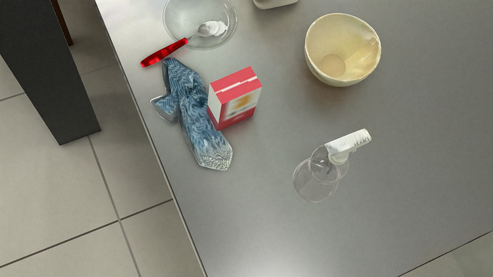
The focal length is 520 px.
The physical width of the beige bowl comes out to 14.4 cm.
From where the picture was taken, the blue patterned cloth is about 91.9 cm away.
